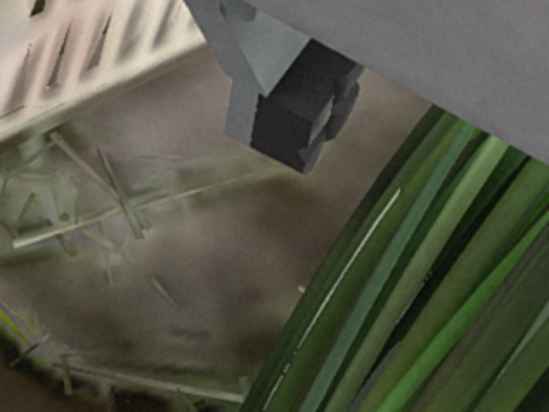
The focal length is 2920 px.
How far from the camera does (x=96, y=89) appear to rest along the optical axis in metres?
0.74

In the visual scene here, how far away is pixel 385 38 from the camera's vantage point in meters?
0.40

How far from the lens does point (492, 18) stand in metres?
0.38

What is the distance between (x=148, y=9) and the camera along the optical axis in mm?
717

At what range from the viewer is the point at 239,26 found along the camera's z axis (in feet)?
1.42

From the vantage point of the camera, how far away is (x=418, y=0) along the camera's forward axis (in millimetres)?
390
